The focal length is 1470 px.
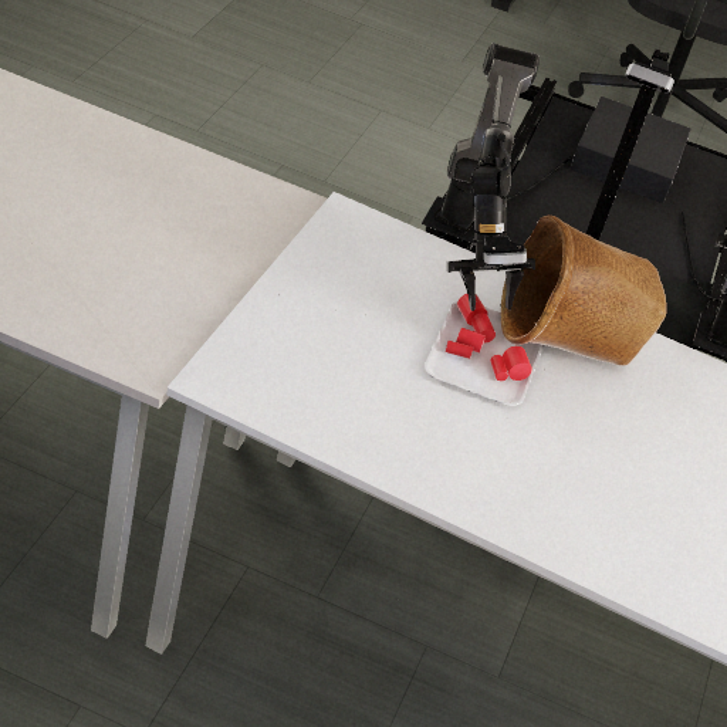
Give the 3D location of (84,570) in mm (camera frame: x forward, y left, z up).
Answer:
(3195, 605, -448)

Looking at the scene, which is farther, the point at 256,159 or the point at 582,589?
the point at 256,159

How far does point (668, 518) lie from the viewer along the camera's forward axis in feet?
8.49

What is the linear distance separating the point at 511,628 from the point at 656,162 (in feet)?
3.65

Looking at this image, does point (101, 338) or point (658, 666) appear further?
point (658, 666)

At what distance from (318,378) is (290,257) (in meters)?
0.35

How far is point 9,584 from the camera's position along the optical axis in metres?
3.13

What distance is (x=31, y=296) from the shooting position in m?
2.70

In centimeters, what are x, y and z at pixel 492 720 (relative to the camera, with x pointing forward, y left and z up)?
(311.7, -27.2, -75.5)

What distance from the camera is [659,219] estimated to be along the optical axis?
3334mm

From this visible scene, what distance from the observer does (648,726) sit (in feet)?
10.46

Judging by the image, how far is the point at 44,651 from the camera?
9.904 ft

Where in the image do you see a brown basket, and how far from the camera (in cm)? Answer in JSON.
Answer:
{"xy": [609, 284], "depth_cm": 274.4}

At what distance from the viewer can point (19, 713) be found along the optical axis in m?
2.90

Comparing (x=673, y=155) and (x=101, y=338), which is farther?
(x=673, y=155)

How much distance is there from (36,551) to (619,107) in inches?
67.33

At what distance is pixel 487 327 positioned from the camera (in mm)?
2827

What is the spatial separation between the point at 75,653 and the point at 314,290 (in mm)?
905
